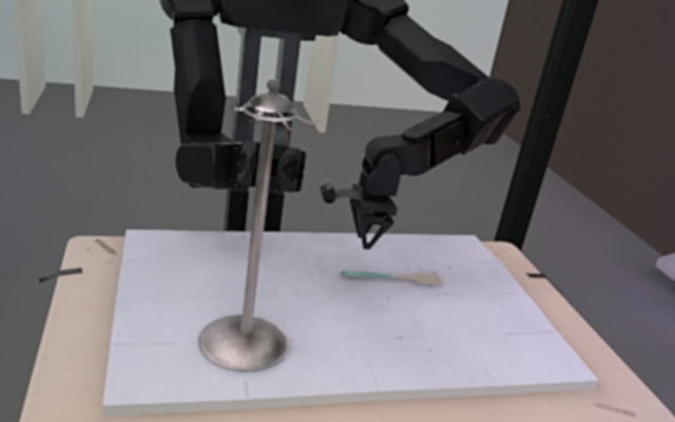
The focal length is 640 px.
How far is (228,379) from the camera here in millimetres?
956

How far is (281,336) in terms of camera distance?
105.2cm

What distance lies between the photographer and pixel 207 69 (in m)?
1.304

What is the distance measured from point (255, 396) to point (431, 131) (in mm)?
554

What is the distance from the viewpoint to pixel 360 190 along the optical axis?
1.204 meters

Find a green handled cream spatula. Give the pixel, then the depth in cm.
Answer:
(419, 279), 128.9 cm

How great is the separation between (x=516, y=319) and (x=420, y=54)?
57.7 cm

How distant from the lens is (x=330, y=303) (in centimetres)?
117.7

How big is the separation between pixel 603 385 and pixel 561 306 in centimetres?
24.1

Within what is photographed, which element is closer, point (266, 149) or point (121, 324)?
point (266, 149)

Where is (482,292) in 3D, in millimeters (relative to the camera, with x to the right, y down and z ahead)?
(292, 164, 1290)

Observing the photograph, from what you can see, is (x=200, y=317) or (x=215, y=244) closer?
(x=200, y=317)

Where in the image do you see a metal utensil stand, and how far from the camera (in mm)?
[254, 348], 1001 mm

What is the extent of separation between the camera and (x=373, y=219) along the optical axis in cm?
117.1

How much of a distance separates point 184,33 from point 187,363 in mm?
679

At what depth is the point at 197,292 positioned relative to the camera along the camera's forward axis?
1.145 m

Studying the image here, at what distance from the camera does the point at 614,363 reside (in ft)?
3.838

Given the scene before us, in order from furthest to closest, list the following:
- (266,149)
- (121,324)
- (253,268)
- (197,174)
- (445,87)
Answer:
(445,87) > (197,174) > (121,324) > (253,268) > (266,149)

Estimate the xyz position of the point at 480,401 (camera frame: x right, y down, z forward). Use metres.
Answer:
(0.228, 0.304, 1.023)
